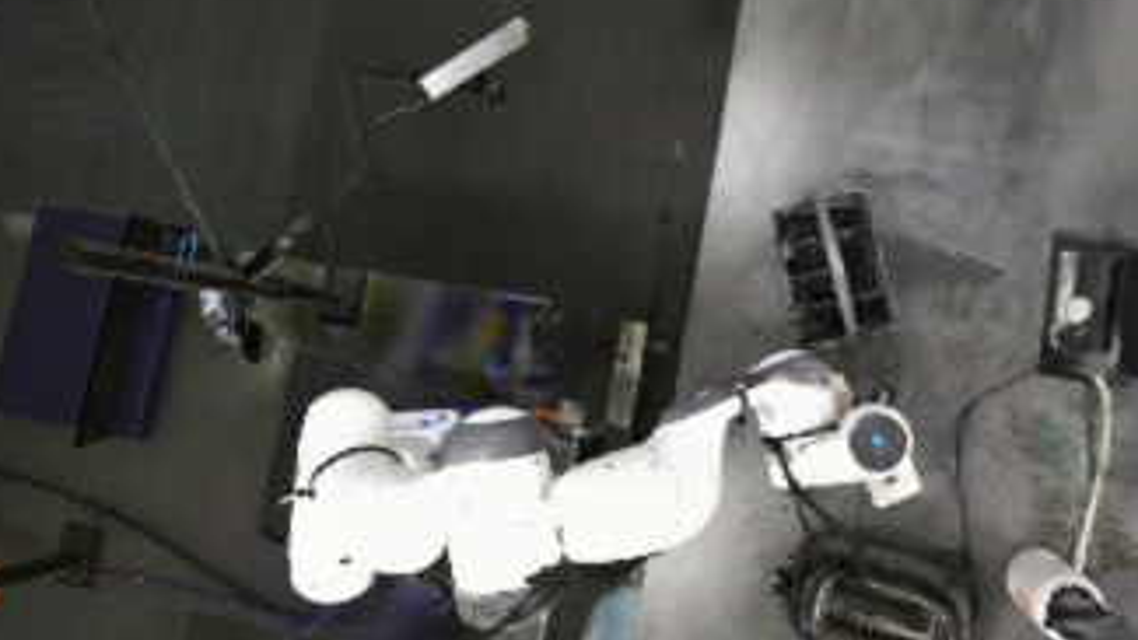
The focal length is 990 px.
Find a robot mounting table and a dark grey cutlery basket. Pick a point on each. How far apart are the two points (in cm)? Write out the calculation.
Robot mounting table: at (334, 320), depth: about 166.4 cm
Dark grey cutlery basket: at (852, 197), depth: about 153.2 cm
Gap across the image: about 87.9 cm
Depth gap = 166.4 - 153.2 = 13.2 cm
Distance = sqrt(gap across the image^2 + depth gap^2) = sqrt(87.9^2 + 13.2^2) = 88.9 cm
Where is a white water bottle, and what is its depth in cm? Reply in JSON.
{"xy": [1034, 578], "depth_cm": 135.3}
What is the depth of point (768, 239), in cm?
162.1
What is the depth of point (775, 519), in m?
1.551
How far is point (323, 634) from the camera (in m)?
1.595
